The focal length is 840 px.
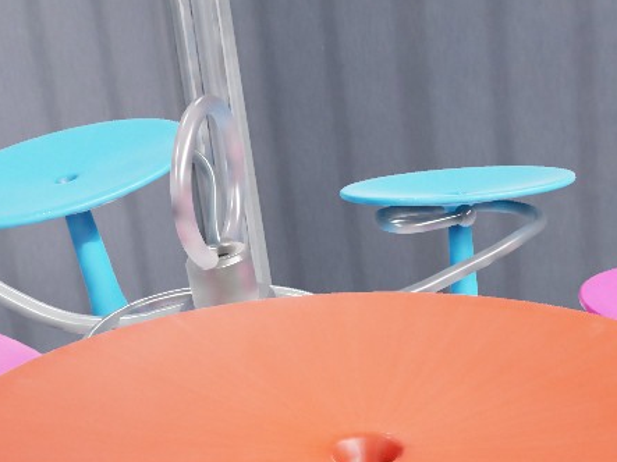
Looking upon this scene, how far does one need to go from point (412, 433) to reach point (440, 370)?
13mm

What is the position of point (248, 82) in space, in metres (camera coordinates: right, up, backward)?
(-0.046, 0.116, -0.658)

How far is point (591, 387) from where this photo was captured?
3.22 inches

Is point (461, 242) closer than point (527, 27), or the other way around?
point (461, 242)

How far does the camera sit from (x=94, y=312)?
0.264 meters

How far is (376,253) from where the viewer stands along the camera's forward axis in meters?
0.653

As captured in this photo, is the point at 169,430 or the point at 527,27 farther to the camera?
the point at 527,27

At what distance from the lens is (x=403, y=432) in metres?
0.080

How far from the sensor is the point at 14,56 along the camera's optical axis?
0.513 m

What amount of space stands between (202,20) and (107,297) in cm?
40.2

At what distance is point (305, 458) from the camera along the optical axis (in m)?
0.076

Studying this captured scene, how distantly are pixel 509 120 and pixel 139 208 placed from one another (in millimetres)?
271

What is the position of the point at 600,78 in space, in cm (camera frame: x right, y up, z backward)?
(18.9, 9.8, -52.3)

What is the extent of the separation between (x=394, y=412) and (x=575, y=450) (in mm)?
19

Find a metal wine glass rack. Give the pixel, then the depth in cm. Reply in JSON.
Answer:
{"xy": [217, 272], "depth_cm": 16.2}

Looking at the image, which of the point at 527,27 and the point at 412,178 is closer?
the point at 412,178

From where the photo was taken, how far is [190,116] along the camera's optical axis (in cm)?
15.2

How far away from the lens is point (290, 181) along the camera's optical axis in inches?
26.37
